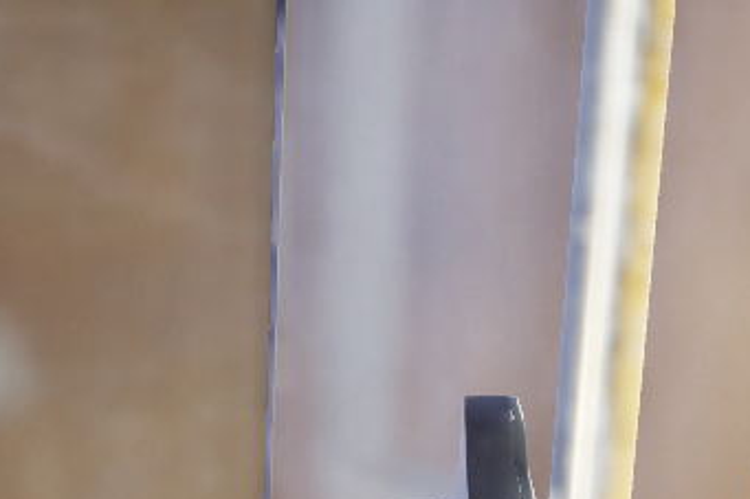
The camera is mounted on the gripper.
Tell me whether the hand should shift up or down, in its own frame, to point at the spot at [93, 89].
Up
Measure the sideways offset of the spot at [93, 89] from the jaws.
7.0 cm to the left
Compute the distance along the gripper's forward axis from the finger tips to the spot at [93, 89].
Around 1.5 cm
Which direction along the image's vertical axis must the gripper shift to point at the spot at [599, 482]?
Down
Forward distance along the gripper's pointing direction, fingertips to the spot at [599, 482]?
Around 2.4 cm
